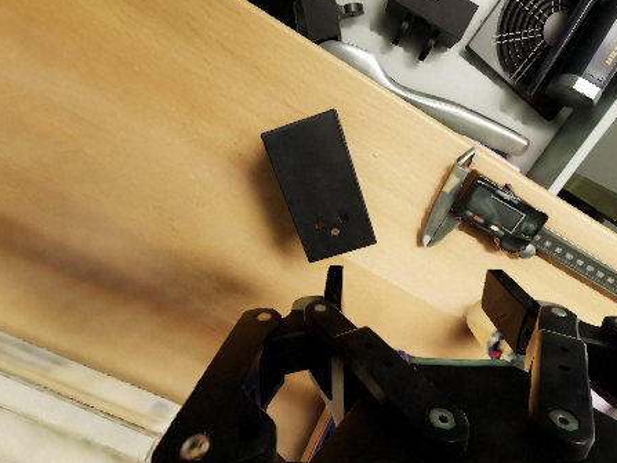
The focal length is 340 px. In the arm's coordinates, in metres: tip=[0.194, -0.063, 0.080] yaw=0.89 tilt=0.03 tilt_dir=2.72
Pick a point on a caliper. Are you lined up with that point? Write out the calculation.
Caliper: pixel (497, 209)
Where the gripper would land: (391, 231)
Offset right in the image ≈ 0.069 m
Offset up in the image ≈ 0.021 m
Image right, in the arm's axes = (cos(yaw), sin(yaw)) = (cos(0.89), sin(0.89)) = (0.629, 0.777)
Image up, in the arm's axes = (-sin(yaw), cos(yaw)) = (-0.777, 0.629)
Move = offset right * image right + offset up * image up = 0.069 * (0.629, 0.777) + 0.021 * (-0.777, 0.629) = (0.027, 0.067) m
Goal = tip + move = (0.194, -0.063) + (0.027, 0.067) = (0.221, 0.004) m
Distance to move = sqrt(0.027^2 + 0.067^2) = 0.072 m
Lined up (within 0.02 m)? 0.072 >= 0.02, so no
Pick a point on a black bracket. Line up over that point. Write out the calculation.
Black bracket: pixel (450, 8)
Where the gripper would land: (391, 231)
Offset right in the image ≈ 0.057 m
Offset up in the image ≈ 0.176 m
Image right, in the arm's axes = (cos(yaw), sin(yaw)) = (cos(0.89), sin(0.89)) = (0.629, 0.777)
Image up, in the arm's axes = (-sin(yaw), cos(yaw)) = (-0.777, 0.629)
Move = offset right * image right + offset up * image up = 0.057 * (0.629, 0.777) + 0.176 * (-0.777, 0.629) = (-0.101, 0.155) m
Goal = tip + move = (0.194, -0.063) + (-0.101, 0.155) = (0.093, 0.092) m
Distance to move = sqrt((-0.101)^2 + 0.155^2) = 0.185 m
Lined up already (within 0.02 m)? 0.185 >= 0.02, so no
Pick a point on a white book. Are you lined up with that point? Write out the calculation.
White book: pixel (46, 441)
Where the gripper would land: (391, 231)
Offset right in the image ≈ -0.245 m
Offset up in the image ≈ -0.144 m
Image right, in the arm's axes = (cos(yaw), sin(yaw)) = (cos(0.89), sin(0.89)) = (0.629, 0.777)
Image up, in the arm's axes = (-sin(yaw), cos(yaw)) = (-0.777, 0.629)
Move = offset right * image right + offset up * image up = -0.245 * (0.629, 0.777) + (-0.144) * (-0.777, 0.629) = (-0.042, -0.281) m
Goal = tip + move = (0.194, -0.063) + (-0.042, -0.281) = (0.152, -0.344) m
Distance to move = sqrt((-0.042)^2 + (-0.281)^2) = 0.284 m
Lined up (within 0.02 m)? 0.284 >= 0.02, so no
